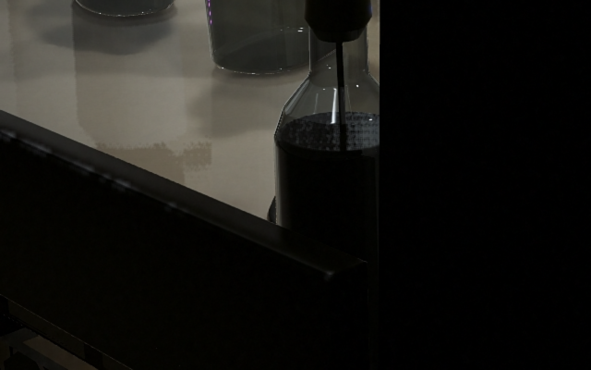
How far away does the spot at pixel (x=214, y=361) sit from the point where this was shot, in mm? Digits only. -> 769
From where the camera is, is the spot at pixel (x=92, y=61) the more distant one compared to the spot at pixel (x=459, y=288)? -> Yep
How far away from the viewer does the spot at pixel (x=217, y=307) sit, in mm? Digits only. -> 755
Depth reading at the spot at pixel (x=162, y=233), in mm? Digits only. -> 773
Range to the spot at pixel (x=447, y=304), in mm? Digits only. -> 658
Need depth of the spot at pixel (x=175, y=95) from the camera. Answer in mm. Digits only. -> 1259
